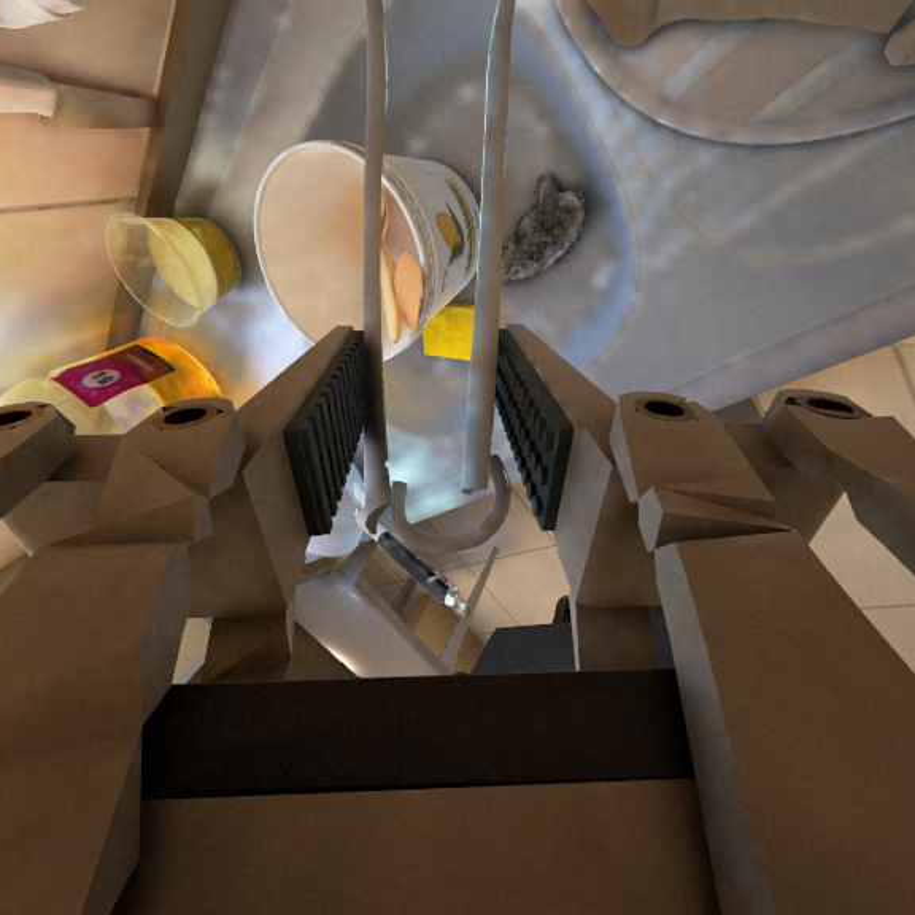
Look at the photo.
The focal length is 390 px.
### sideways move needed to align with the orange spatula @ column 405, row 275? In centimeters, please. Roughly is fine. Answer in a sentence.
The lateral shift required before the jaws line up with the orange spatula @ column 405, row 275 is 2 cm left.

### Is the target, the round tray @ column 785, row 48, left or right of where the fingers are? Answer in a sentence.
The lateral correction needed for the round tray @ column 785, row 48 is to the right.

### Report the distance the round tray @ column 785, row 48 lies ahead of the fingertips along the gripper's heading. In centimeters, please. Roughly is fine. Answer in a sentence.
Ignoring sideways offset, the round tray @ column 785, row 48 is ahead of the fingertips along the tool axis by 22 cm.

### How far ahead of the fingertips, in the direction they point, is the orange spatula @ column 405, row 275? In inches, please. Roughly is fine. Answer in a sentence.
Measured along the approach axis, the fingertips are short of the orange spatula @ column 405, row 275 by 11 in.

